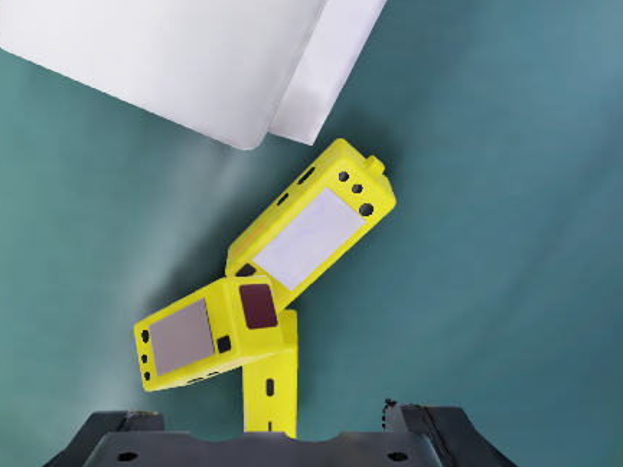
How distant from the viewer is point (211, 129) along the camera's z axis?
0.526ft

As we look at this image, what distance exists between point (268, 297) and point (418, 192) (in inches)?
2.69

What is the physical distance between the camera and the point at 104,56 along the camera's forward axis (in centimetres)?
15.1

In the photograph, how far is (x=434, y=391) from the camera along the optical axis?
0.926 feet

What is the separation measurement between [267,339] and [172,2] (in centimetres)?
10.8

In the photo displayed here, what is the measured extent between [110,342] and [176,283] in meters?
0.040

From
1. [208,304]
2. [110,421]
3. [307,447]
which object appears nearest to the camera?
[307,447]

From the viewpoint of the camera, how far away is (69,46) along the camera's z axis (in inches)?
5.90

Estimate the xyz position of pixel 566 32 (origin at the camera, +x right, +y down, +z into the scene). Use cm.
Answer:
(8.3, -6.6, 21.6)

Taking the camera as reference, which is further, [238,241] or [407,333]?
[407,333]

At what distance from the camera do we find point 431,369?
277 mm

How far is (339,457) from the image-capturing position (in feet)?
0.209

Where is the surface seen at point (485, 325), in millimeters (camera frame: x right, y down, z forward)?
(70, 37, 268)

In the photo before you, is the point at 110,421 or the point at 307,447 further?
the point at 110,421

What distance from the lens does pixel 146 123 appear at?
0.224 m

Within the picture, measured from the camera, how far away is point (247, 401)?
0.814 feet

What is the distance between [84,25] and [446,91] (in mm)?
123

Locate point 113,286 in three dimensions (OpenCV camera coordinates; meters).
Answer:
(-0.077, 0.020, 0.253)

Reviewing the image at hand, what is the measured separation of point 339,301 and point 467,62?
0.102 m

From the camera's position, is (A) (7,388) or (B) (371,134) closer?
(B) (371,134)

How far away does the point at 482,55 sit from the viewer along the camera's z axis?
0.715 feet

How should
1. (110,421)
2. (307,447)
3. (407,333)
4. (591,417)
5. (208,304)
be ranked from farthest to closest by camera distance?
(591,417), (407,333), (208,304), (110,421), (307,447)
